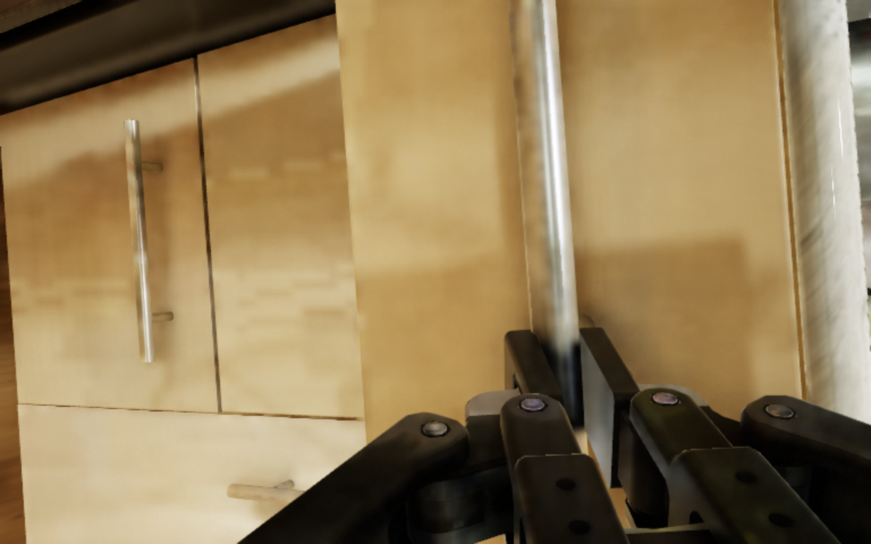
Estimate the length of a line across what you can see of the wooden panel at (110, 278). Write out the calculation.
Physical span ≈ 29.4 cm
Endpoints: (97, 86), (120, 407)
Span in pixels = sqrt((120 - 97)^2 + (407 - 86)^2) = 322 px
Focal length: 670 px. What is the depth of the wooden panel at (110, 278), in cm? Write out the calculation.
Depth = focal length * physical span / span in pixels = 670 * 29.4 / 322 = 61.2 cm
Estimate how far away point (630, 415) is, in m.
0.123
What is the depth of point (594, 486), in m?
0.091
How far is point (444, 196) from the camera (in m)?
0.200
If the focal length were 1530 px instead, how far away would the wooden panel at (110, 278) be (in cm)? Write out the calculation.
Depth = focal length * physical span / span in pixels = 1530 * 29.4 / 322 = 139.7 cm
